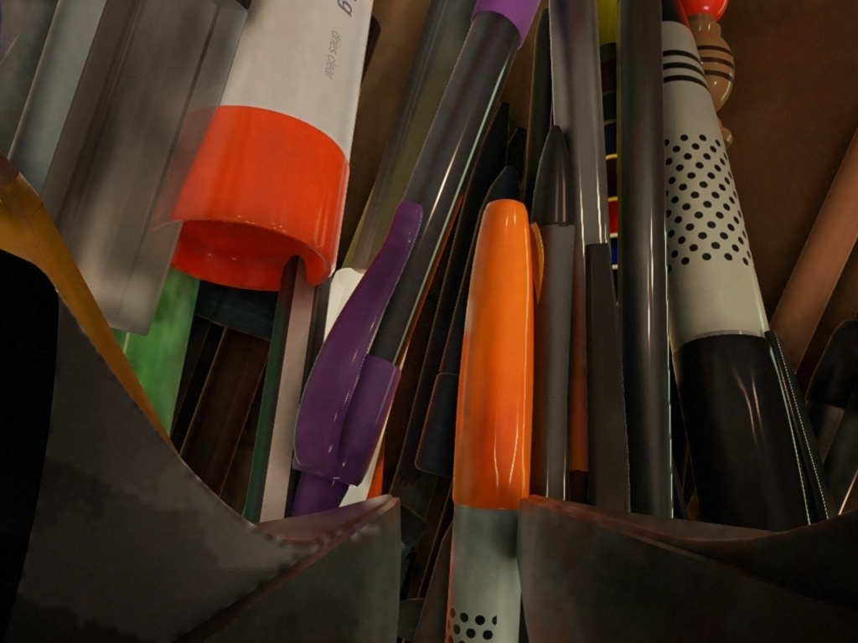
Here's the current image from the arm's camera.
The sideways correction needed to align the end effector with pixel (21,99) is 6.3 centimetres to the left.
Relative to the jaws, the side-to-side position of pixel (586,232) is 2.2 centimetres to the right.
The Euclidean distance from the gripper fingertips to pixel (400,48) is 10.3 centimetres.
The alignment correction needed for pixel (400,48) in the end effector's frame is 1.1 centimetres to the left and 5.5 centimetres up.
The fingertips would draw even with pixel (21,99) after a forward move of 2.4 centimetres.
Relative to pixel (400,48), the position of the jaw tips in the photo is lower.
